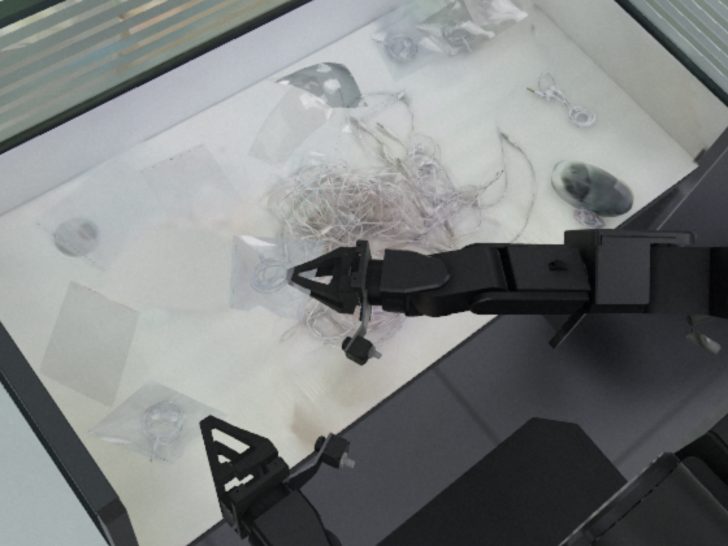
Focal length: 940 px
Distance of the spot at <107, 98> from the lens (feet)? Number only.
3.9
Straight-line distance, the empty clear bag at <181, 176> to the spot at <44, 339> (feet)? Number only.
1.0
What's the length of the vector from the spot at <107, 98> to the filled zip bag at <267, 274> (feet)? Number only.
1.0
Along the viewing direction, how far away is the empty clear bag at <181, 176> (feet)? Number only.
4.3
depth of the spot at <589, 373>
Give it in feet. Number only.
6.9
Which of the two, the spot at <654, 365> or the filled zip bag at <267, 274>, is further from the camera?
spot at <654, 365>
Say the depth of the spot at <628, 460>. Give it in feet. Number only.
6.7
